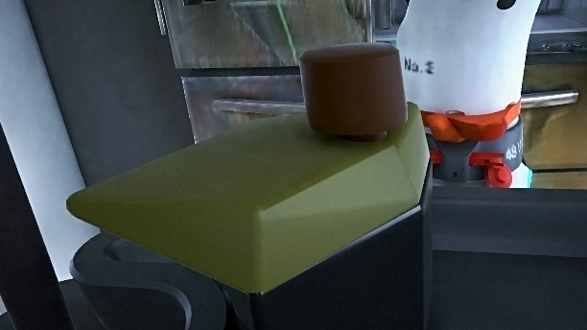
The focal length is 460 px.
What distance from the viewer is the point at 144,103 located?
1.21 meters

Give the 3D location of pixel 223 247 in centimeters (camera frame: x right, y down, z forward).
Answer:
(-2.2, 2.6, 14.4)

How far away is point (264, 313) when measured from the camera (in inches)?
5.75

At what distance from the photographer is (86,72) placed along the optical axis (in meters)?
1.20

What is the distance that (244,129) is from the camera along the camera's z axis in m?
0.21

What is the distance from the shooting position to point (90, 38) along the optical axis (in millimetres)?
1157

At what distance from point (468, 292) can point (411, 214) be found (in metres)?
0.11

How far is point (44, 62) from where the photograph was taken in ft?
3.97

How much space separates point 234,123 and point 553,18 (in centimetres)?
77.2

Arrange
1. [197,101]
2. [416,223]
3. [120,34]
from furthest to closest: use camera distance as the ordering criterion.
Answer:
1. [120,34]
2. [197,101]
3. [416,223]

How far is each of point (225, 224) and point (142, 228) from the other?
0.03m

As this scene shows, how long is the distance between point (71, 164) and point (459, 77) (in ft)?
3.97

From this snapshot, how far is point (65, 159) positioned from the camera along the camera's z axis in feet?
4.21

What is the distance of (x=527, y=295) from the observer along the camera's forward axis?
0.25 m

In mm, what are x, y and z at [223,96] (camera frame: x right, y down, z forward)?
(-156, -153, 1026)

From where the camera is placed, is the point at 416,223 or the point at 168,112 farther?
the point at 168,112

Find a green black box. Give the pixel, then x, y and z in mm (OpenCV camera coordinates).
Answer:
(320,186), at (9, 7, 155)

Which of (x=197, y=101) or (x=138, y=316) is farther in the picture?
(x=197, y=101)
